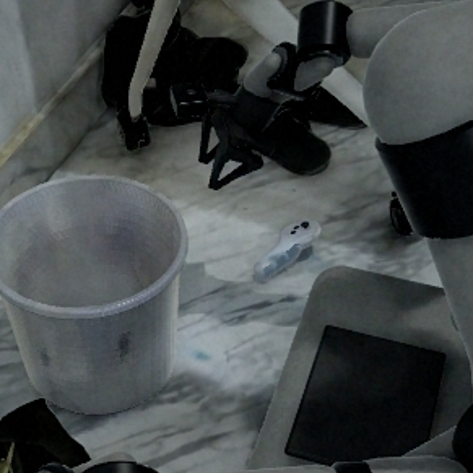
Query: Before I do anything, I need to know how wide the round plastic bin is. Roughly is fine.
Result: 0.2 m
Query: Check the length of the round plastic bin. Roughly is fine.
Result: 0.3 m
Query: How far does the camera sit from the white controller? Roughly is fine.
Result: 1.4 m
